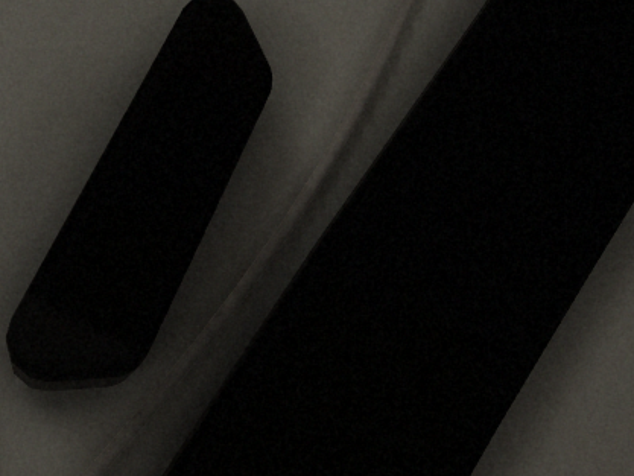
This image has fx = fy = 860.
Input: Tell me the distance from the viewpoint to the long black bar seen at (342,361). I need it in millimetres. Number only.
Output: 137
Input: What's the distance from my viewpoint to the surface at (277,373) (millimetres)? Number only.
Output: 134
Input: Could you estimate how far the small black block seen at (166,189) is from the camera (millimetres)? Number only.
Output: 127
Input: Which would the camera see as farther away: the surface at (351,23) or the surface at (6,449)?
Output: surface at (351,23)
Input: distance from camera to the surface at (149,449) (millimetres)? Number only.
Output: 137
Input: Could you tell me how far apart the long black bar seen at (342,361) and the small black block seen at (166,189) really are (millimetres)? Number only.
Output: 38
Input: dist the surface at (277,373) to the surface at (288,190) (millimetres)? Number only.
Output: 37
